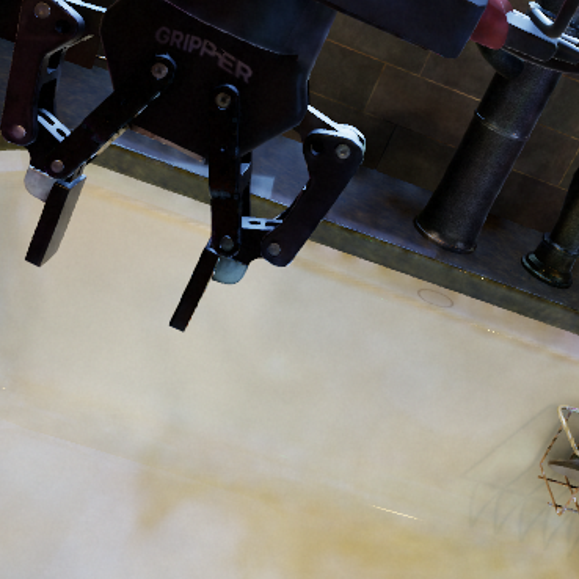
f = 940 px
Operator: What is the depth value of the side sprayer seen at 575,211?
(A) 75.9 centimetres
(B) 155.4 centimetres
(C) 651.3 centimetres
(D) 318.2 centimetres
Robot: (A)
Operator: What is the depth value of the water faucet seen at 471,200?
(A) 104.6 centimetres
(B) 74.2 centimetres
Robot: (B)
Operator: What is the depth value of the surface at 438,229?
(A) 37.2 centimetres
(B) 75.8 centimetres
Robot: (B)
